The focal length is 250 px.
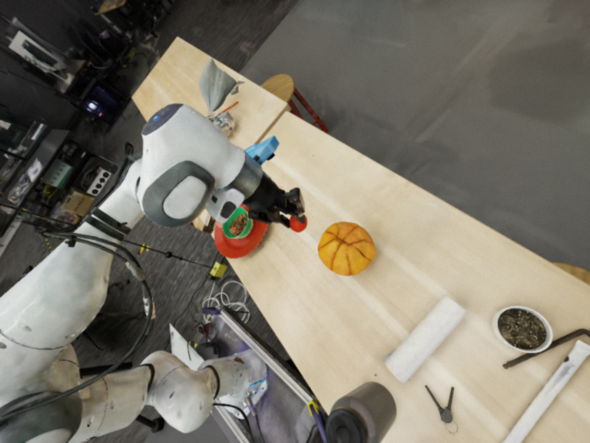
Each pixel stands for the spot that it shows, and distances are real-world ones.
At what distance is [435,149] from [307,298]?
58.12 inches

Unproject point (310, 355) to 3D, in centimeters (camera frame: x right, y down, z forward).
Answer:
(4.3, 36.6, 69.4)

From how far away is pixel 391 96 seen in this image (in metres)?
1.99

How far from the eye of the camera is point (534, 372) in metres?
0.48

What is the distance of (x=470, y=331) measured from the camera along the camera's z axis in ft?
1.79

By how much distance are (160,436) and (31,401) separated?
0.96 meters

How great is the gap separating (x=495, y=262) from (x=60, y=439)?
0.84 m

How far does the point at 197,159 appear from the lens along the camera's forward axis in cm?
37.2

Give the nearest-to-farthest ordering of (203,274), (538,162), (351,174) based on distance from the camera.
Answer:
1. (351,174)
2. (538,162)
3. (203,274)

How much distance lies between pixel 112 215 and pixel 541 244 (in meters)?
1.78

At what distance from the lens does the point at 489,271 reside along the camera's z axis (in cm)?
56.4

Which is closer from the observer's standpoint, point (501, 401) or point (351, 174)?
point (501, 401)

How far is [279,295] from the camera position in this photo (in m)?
0.80

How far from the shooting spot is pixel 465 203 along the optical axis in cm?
150.2

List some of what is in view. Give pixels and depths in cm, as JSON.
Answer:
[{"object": "dark grey bottle", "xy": [379, 400], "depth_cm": 50.4}, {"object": "white plant pot", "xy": [528, 329], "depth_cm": 47.5}, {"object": "long white strip", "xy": [559, 376], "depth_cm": 45.2}, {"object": "white cardboard roll", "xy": [441, 316], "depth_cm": 53.7}]

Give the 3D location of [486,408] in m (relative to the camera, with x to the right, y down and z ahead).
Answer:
(0.375, 0.365, 0.497)

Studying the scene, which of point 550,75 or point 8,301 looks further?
point 550,75

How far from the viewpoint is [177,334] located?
1136 millimetres
